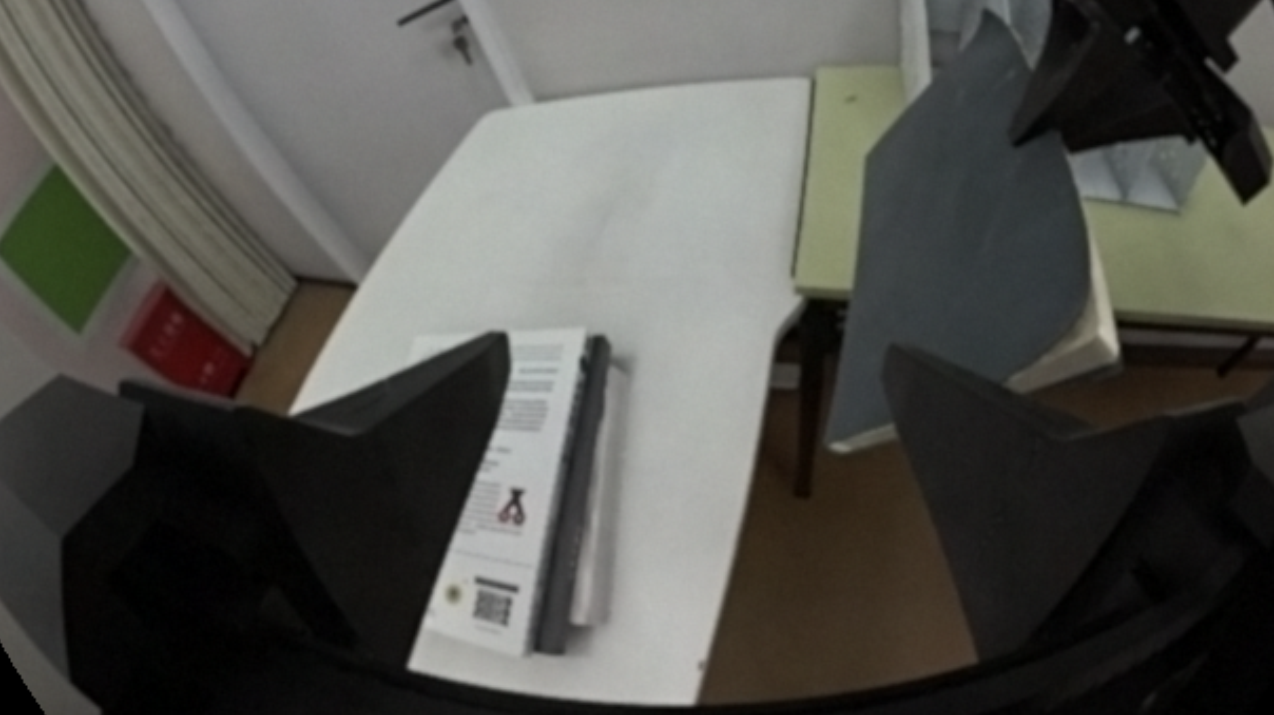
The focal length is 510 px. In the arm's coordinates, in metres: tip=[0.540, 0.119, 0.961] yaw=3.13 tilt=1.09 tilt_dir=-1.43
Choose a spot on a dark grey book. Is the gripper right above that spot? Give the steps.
Dark grey book: pixel (585, 433)
Where the gripper would land: (788, 604)
Offset right in the image ~ -0.128 m
Offset up in the image ~ 0.087 m
Image right, in the arm's axes = (cos(yaw), sin(yaw)) = (cos(3.13), sin(3.13)) = (-1.000, 0.012)
Image up, in the arm's axes = (-sin(yaw), cos(yaw)) = (-0.012, -1.000)
Move = offset right * image right + offset up * image up = -0.128 * (-1.000, 0.012) + 0.087 * (-0.012, -1.000) = (0.127, -0.089) m
Goal = tip + move = (0.540, 0.119) + (0.127, -0.089) = (0.667, 0.030) m
Length of the move = sqrt(0.127**2 + (-0.089)**2) = 0.155 m
Lined up (within 0.02 m)? 0.155 >= 0.02, so no
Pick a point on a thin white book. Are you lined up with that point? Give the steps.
Thin white book: pixel (600, 587)
Where the gripper would land: (788, 604)
Offset right in the image ~ -0.119 m
Offset up in the image ~ -0.024 m (measured parallel to the ground, though from here the point appears above the landing spot)
Image right, in the arm's axes = (cos(yaw), sin(yaw)) = (cos(3.13), sin(3.13)) = (-1.000, 0.012)
Image up, in the arm's axes = (-sin(yaw), cos(yaw)) = (-0.012, -1.000)
Move = offset right * image right + offset up * image up = -0.119 * (-1.000, 0.012) + (-0.024) * (-0.012, -1.000) = (0.119, 0.023) m
Goal = tip + move = (0.540, 0.119) + (0.119, 0.023) = (0.659, 0.142) m
Length of the move = sqrt(0.119**2 + 0.023**2) = 0.121 m
Lined up (within 0.02 m)? 0.121 >= 0.02, so no
